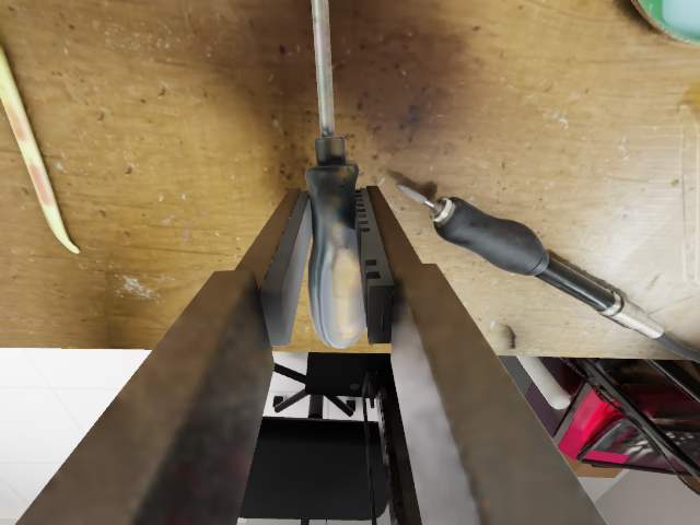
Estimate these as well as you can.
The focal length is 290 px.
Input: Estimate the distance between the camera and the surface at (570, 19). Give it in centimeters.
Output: Around 12 centimetres
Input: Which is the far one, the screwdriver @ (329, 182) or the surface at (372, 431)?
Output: The surface at (372, 431)
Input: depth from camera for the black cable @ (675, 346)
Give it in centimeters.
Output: Around 20 centimetres
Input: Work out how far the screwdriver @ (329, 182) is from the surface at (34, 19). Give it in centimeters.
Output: Around 14 centimetres
